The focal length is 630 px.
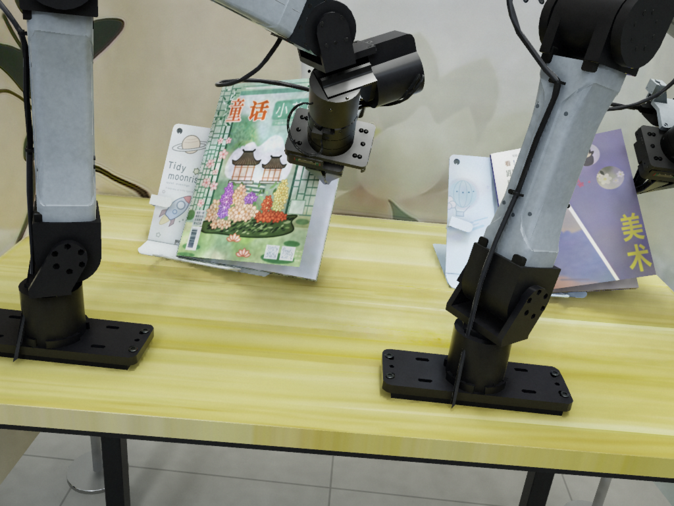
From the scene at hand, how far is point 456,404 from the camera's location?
0.667 meters

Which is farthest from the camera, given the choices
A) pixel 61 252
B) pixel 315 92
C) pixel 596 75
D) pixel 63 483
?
pixel 63 483

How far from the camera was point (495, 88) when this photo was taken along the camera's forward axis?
1063mm

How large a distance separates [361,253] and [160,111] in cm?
41.9

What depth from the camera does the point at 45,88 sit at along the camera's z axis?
0.575 m

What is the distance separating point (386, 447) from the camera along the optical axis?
0.619 metres

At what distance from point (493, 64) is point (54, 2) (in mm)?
721

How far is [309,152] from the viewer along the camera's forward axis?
0.767 meters

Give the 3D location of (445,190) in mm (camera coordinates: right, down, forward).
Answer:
(196, -113, 1140)

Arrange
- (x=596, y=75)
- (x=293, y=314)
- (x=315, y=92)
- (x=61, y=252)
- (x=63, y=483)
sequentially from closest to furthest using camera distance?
(x=596, y=75) < (x=61, y=252) < (x=315, y=92) < (x=293, y=314) < (x=63, y=483)

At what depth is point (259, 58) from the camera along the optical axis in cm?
103.2

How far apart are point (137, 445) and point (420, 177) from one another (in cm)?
102.9

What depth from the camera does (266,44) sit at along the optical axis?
102.3cm

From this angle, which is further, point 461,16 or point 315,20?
point 461,16

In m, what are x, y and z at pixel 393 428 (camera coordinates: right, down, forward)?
(0.056, 0.172, 0.623)

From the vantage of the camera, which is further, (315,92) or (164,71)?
(164,71)

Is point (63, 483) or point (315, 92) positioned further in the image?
point (63, 483)

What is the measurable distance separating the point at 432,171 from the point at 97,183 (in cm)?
59.6

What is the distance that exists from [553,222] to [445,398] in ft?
0.691

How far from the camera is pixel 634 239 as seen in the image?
2.891 feet

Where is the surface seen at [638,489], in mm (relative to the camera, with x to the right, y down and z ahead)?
(777, 607, 1633)

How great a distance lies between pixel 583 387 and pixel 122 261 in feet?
2.070

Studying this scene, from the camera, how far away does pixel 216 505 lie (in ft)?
4.797
